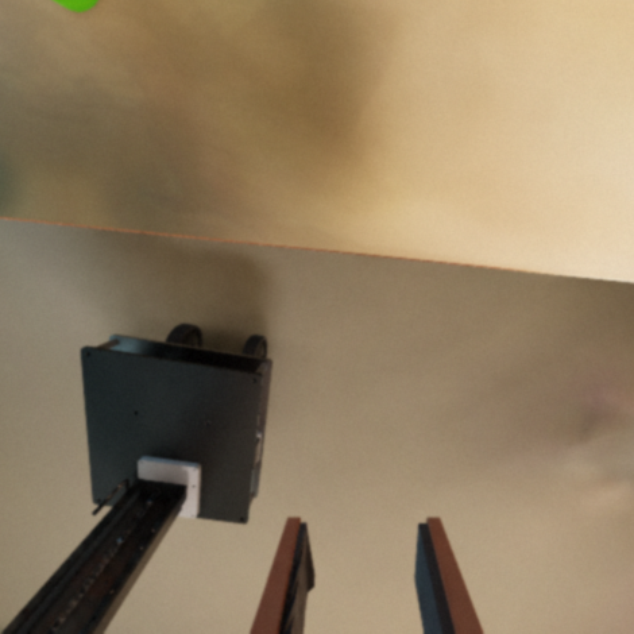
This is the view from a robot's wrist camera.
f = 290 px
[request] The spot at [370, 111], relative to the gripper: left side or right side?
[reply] right
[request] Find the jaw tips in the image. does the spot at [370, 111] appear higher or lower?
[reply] higher
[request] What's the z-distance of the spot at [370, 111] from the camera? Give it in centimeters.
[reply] 30.2 centimeters
